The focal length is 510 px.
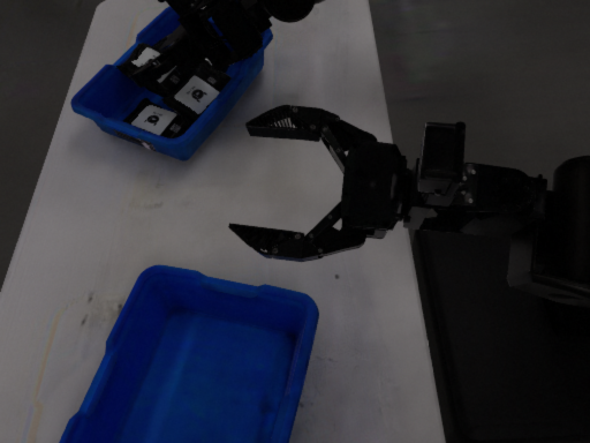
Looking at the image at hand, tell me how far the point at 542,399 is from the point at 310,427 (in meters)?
0.686

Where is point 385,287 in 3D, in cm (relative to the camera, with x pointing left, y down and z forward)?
(-12.6, 9.2, 71.0)

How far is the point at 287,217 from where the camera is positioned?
2.594 ft

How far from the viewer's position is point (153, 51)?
0.924 m

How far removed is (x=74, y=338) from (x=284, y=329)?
291mm

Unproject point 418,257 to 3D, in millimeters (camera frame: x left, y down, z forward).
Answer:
(-322, 94, 1328)

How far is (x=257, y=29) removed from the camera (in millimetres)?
759

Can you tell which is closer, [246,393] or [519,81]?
[246,393]

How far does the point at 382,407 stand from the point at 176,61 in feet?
1.983

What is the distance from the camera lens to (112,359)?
0.610 meters

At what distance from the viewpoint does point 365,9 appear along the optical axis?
1.075m

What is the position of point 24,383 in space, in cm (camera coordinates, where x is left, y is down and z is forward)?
(35.6, 21.3, 67.4)

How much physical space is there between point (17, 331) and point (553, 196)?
69.4cm

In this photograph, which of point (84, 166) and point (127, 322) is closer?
point (127, 322)

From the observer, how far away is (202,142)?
34.53 inches

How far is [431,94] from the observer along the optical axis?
199.5 centimetres

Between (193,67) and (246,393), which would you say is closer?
(246,393)

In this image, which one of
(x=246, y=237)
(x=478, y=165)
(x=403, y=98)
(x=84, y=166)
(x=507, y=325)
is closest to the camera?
(x=478, y=165)

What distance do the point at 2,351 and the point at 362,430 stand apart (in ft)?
1.625

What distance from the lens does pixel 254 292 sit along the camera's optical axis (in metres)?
0.644

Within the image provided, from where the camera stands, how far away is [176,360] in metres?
0.673

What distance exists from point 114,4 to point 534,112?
58.81 inches

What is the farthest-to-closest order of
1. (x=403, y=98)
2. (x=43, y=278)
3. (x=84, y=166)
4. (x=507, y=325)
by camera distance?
(x=403, y=98) → (x=507, y=325) → (x=84, y=166) → (x=43, y=278)
